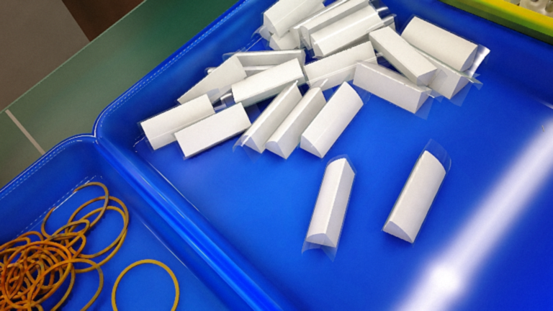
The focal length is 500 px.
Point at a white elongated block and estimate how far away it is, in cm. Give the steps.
Pixel: (268, 88)
Opposite edges: (221, 101), (304, 68)
Size in the image = √((304 − 221)² + (101 − 68)²) = 89 px
Actual size ≈ 6.5 cm
Distance = focal length × actual size / size in the image = 500 × 6.5 / 89 = 36.5 cm
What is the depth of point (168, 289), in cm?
31.1
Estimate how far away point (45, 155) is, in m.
0.35
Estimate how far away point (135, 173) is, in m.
0.33
